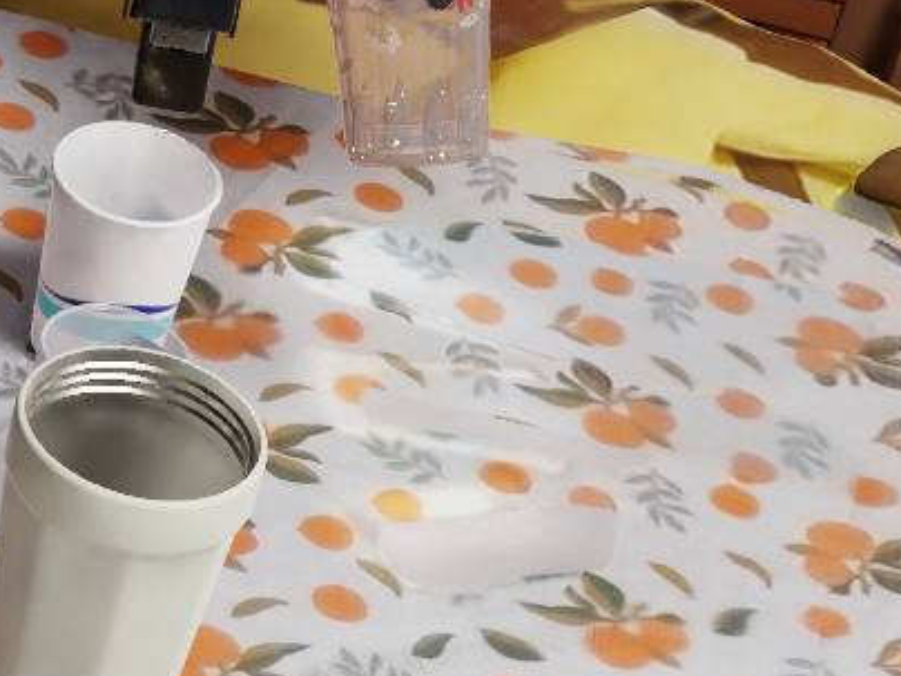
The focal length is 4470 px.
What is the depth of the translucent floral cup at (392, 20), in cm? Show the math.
Physical span ≈ 6.0 cm
Endpoints: (330, 28), (488, 8)
Span in the image = √((488 - 330)² + (28 - 8)²) = 159 px
Depth = focal length · physical span / span in the image = 4470 · 6.0 / 159 = 168.7 cm
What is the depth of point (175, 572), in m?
1.529
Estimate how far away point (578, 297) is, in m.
1.891
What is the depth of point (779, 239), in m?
1.959
